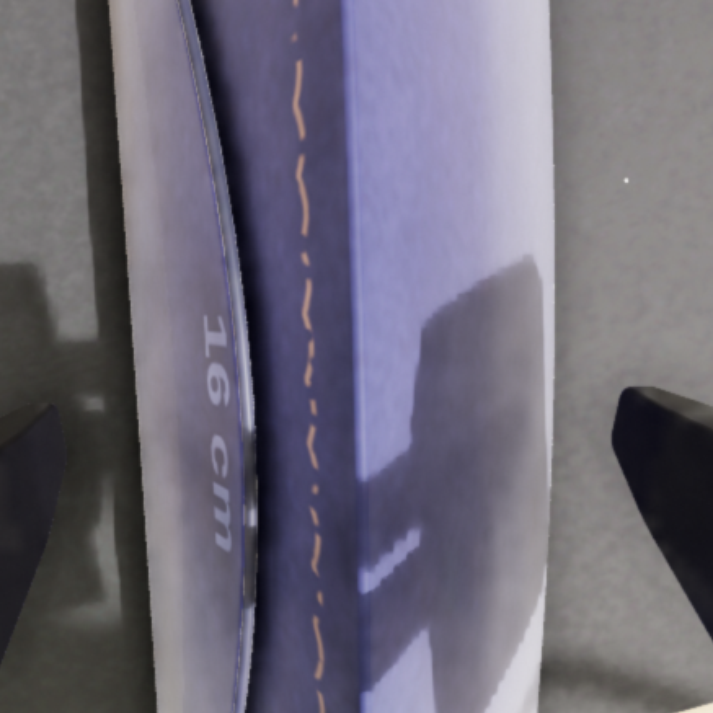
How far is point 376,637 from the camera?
78mm

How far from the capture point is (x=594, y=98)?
5.23 inches

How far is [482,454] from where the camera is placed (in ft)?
0.337

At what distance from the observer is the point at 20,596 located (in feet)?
0.291

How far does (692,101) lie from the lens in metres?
0.135

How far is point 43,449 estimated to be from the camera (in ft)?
0.318

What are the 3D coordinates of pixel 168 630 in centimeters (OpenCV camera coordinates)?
(-3.4, 4.9, 12.0)

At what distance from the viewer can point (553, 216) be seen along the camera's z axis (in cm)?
13.3

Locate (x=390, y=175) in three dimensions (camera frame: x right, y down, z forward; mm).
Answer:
(3, -19, 78)

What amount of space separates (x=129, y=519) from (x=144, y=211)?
5.8 centimetres

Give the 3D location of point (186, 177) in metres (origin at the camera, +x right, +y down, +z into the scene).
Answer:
(-0.023, -0.024, 0.095)

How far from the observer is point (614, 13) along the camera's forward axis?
132 mm

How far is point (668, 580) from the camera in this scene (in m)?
0.143
